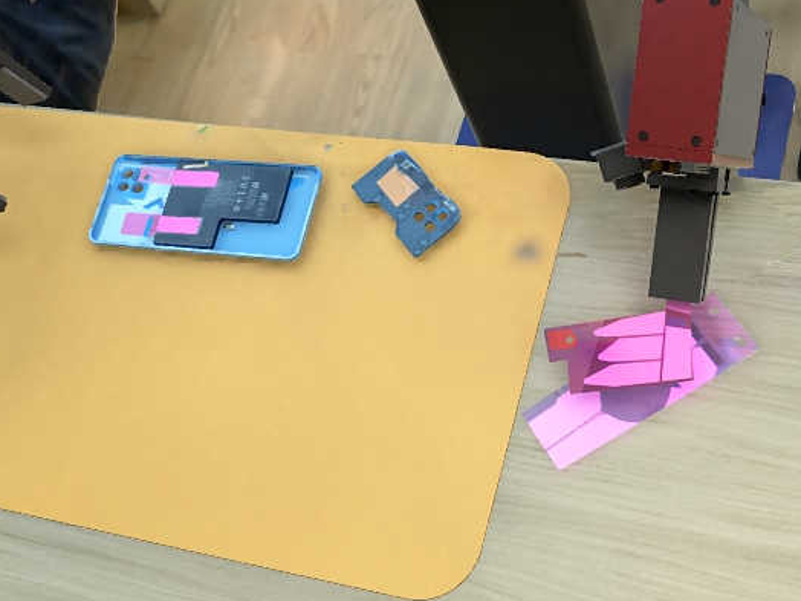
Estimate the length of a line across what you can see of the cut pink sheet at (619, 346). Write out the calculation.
Real size: about 8.3 cm
Edge pixels: (548, 355), (690, 339)
Size in the image = sqrt((690 - 548)^2 + (355 - 339)^2) = 143 px
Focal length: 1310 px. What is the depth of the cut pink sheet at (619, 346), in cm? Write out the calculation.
Distance from the camera = focal length * real size / size in the image = 1310 * 8.3 / 143 = 76.0 cm
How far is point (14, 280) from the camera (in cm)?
93.0
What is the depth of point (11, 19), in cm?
151.3
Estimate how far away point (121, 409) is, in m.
0.86
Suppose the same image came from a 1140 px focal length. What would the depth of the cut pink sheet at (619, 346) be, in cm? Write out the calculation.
Distance from the camera = focal length * real size / size in the image = 1140 * 8.3 / 143 = 66.2 cm
